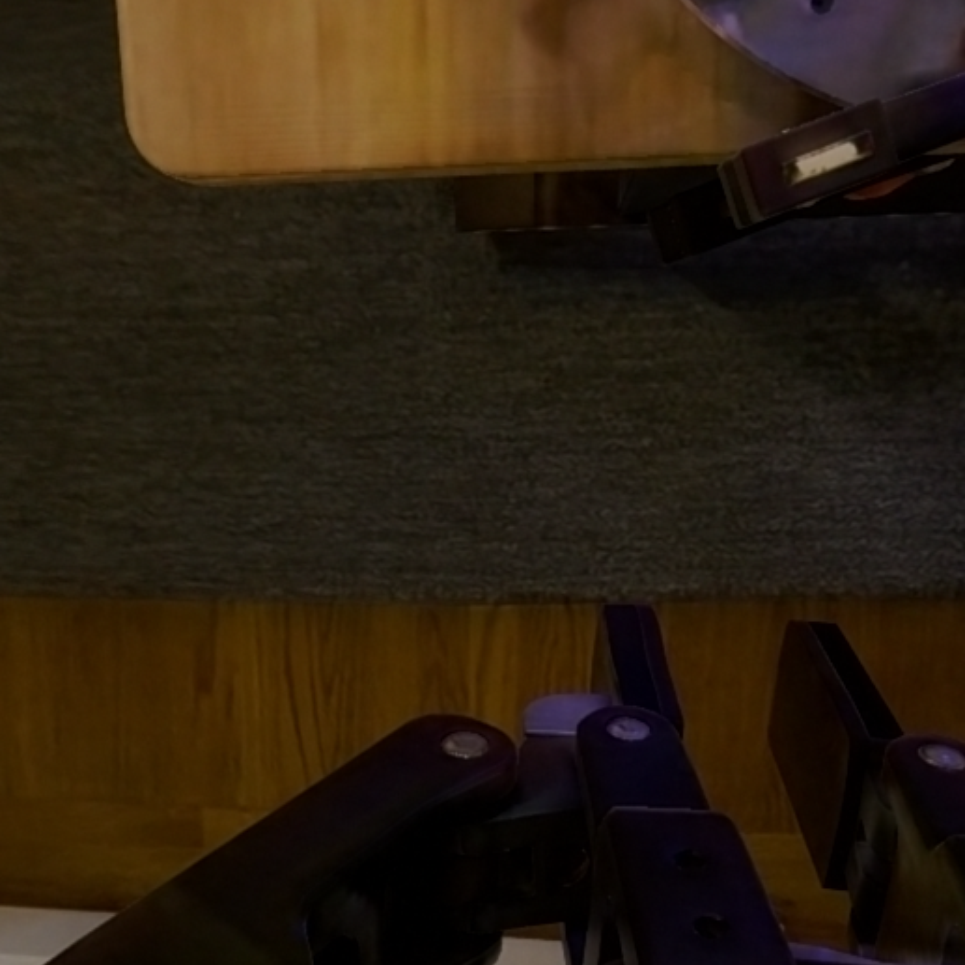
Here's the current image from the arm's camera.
- What's the horizontal offset of pixel [779, 13] from the tool tip in this view?
- Right by 30mm.
- Give the along-axis distance from the fingertip plane to pixel [779, 13].
- 153mm.
